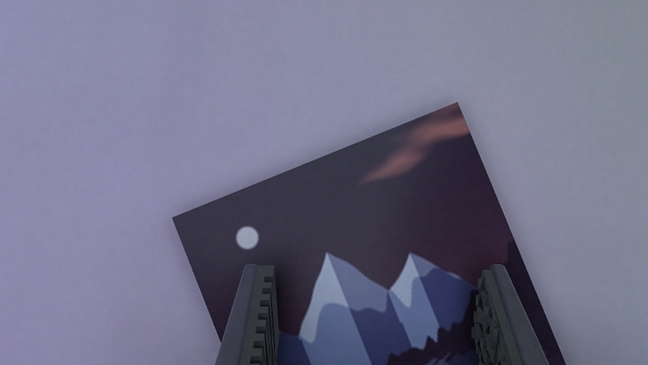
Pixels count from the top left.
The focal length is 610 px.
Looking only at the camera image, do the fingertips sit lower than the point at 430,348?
nope
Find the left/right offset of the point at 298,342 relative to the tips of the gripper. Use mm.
left: 20 mm
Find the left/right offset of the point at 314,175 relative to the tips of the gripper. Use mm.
left: 16 mm
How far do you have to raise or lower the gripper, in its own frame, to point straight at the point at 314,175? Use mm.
up: 16 mm
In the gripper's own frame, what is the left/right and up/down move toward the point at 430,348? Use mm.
right: 18 mm / down: 27 mm
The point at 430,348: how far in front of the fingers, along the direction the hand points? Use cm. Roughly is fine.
1 cm
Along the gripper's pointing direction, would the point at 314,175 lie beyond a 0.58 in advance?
yep
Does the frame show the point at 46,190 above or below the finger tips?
above
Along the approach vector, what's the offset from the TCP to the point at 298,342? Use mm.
11 mm
